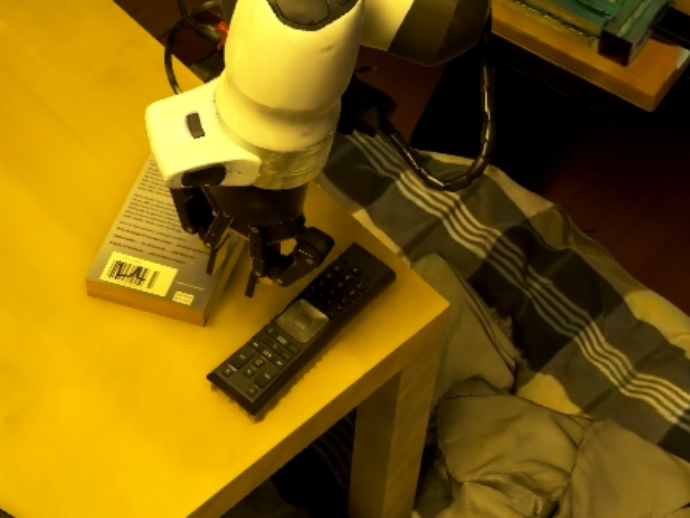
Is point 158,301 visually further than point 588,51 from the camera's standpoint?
No

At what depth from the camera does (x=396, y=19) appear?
1105mm

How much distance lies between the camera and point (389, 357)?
1370 mm

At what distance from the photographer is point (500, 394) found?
1.749 metres

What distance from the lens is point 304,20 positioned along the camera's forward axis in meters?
1.013

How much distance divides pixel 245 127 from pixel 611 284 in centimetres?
89.6

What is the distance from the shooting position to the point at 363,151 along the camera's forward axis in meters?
1.970

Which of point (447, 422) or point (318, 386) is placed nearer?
point (318, 386)

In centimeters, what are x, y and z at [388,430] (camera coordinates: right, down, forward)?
(4.1, 16.1, 152.4)

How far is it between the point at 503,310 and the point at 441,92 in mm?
981

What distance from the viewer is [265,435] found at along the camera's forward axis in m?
1.318

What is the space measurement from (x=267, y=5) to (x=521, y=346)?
0.885 m

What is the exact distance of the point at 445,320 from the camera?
4.625ft

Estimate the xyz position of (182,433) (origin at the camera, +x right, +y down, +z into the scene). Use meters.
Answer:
(-0.133, 0.142, 1.316)

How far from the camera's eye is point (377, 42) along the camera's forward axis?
112.8 centimetres

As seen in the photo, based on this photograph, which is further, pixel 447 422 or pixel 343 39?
pixel 447 422

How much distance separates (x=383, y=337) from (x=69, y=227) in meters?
0.296
